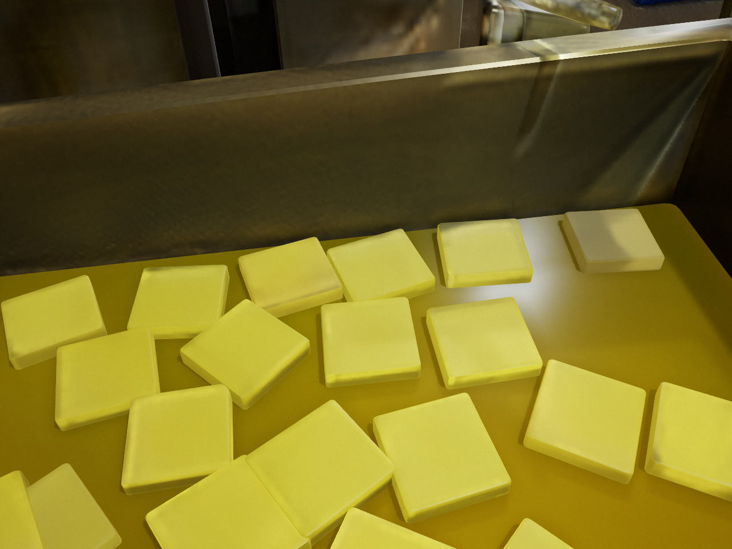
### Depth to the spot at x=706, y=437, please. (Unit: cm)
~31.6 cm.

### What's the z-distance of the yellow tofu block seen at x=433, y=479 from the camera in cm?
~30.3 cm.

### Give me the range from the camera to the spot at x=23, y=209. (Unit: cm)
~38.9 cm.

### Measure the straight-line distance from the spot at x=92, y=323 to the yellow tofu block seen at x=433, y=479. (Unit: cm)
~21.1 cm.

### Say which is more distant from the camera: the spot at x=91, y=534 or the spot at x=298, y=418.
The spot at x=298, y=418.

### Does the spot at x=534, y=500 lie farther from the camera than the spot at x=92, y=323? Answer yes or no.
No.

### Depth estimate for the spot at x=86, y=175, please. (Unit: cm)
~38.0 cm.

